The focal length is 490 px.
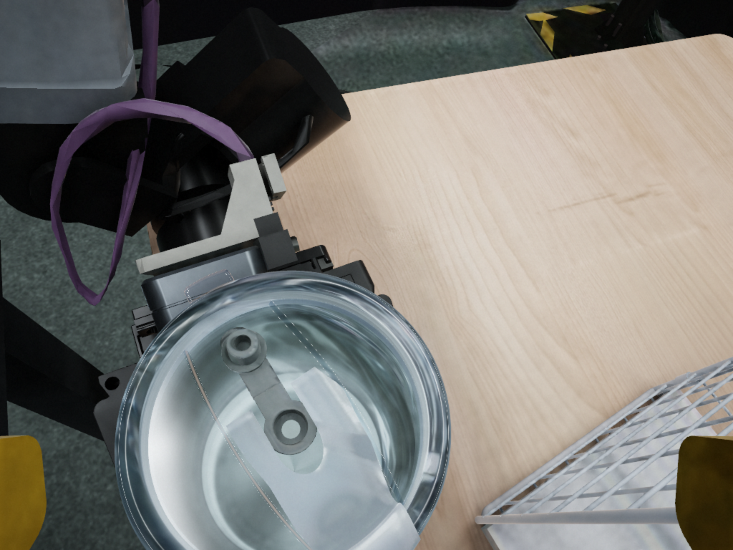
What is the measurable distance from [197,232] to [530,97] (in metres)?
0.33

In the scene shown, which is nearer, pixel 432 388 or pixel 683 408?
pixel 432 388

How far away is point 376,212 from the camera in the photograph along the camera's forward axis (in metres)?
0.36

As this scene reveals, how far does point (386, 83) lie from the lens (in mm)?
1357

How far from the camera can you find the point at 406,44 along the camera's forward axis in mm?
1440

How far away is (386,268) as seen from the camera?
339 mm

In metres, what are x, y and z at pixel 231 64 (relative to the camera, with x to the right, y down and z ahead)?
(-0.062, -0.097, 0.226)

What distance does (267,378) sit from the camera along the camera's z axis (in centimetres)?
14.0

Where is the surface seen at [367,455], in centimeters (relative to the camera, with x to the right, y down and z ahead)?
(0.0, 4.9, 13.2)

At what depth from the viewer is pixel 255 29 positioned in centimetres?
22.3

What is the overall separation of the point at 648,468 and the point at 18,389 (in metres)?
0.45

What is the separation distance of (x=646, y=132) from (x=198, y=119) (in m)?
0.40

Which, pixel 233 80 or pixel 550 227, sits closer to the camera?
pixel 233 80

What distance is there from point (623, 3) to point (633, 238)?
1.50m

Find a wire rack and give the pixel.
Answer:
(694, 377)

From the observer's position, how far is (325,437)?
13.3 cm

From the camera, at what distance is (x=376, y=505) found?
4.99 inches

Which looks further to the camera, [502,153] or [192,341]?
[502,153]
